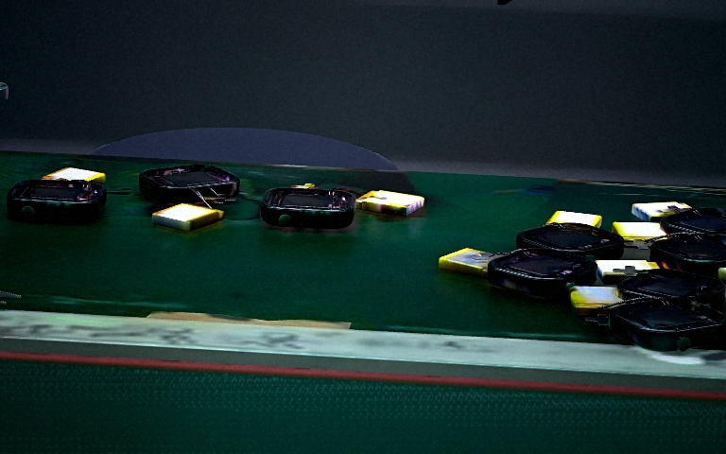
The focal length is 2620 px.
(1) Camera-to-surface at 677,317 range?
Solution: It's about 1134 millimetres away.
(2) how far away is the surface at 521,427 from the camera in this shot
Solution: The depth is 1034 millimetres.
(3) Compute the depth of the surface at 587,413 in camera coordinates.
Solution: Depth: 1053 millimetres.
